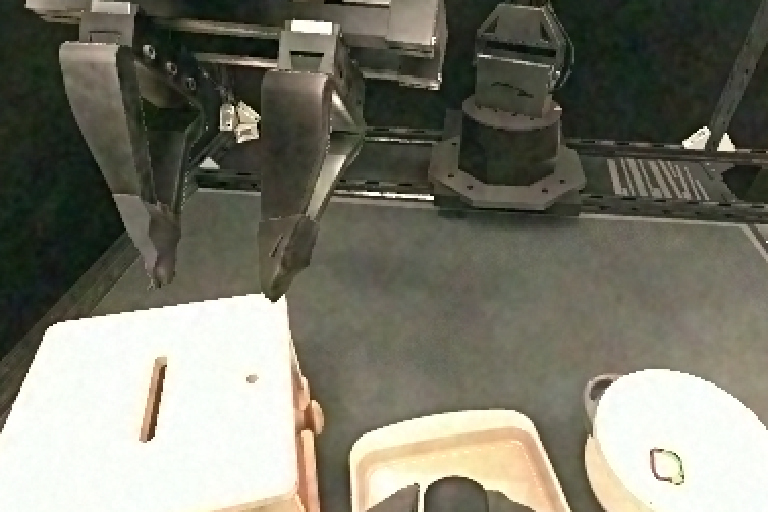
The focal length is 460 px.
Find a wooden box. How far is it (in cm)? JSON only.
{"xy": [127, 482], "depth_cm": 22.8}
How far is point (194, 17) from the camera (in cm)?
16.0
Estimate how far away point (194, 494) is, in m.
0.225
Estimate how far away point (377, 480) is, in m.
0.344
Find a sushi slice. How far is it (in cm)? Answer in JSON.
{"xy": [667, 484], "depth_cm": 32.5}
